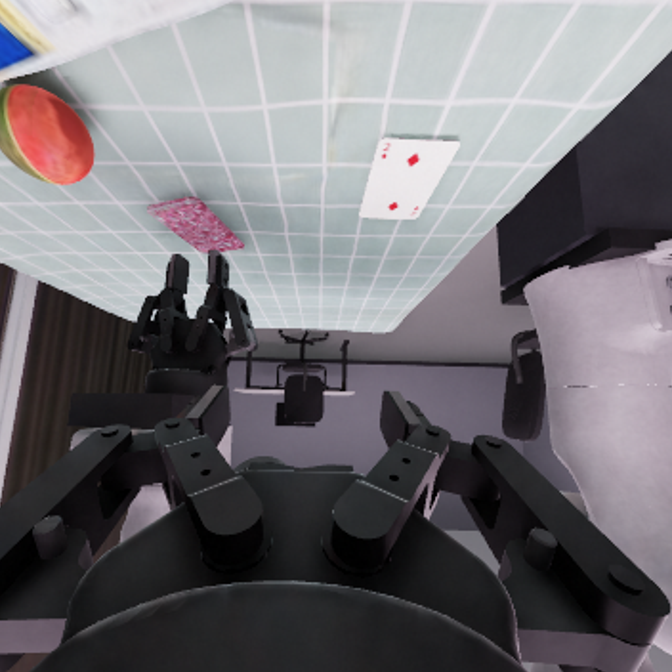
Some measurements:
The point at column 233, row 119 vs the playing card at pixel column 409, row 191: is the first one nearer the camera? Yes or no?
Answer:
yes
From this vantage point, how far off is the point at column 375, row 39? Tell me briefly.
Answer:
The point at column 375, row 39 sits about 7.0 inches away.
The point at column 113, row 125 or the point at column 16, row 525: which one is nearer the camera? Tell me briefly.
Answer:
The point at column 16, row 525 is closer to the camera.
